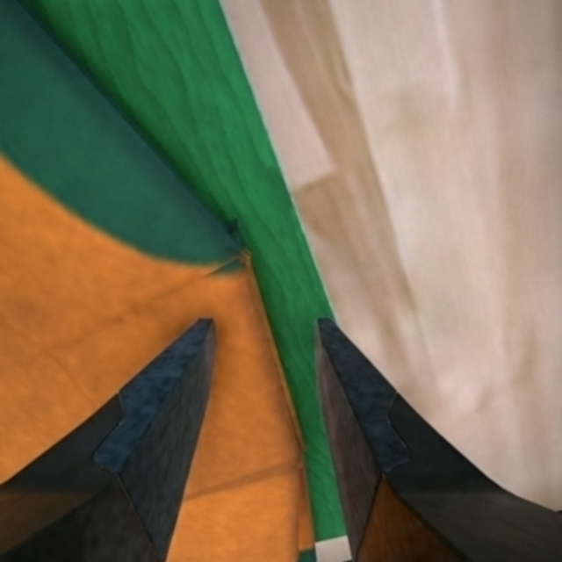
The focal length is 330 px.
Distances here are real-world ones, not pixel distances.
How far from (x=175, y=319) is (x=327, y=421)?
0.052 m

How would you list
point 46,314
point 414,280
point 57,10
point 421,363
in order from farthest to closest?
point 421,363
point 414,280
point 46,314
point 57,10

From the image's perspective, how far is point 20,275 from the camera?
0.295 feet

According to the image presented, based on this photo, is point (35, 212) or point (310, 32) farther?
point (310, 32)

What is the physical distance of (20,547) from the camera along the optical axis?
0.110ft

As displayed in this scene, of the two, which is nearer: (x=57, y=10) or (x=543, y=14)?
(x=57, y=10)

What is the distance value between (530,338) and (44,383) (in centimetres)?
25.5

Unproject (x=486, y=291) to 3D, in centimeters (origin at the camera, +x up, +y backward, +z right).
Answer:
(-0.6, -19.3, 12.1)

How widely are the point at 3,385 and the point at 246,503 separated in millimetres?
98

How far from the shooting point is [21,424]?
0.114 metres

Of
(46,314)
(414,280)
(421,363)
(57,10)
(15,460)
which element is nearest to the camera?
(57,10)

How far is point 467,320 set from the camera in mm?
201

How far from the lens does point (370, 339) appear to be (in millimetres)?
206

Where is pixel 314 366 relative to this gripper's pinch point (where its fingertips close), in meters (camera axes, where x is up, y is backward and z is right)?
(-0.014, -0.015, 0.017)

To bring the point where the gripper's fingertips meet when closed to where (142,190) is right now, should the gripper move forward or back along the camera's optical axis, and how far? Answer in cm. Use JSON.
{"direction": "back", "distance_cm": 1.9}

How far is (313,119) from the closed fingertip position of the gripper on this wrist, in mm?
109

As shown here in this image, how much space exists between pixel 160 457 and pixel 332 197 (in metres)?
0.141

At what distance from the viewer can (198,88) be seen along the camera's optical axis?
81 mm

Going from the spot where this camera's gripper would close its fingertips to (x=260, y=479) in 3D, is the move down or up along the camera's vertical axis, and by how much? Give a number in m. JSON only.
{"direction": "down", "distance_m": 0.060}

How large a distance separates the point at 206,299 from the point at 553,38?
18.5 cm

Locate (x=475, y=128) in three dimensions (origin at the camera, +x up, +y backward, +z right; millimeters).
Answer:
(73, -157, 93)

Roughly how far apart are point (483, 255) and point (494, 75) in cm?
8.8

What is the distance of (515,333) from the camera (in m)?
0.205

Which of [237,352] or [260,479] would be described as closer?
[237,352]

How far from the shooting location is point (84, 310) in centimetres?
9.5

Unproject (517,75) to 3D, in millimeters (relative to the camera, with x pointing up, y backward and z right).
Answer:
(93, -149, 107)

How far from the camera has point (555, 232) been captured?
179 millimetres
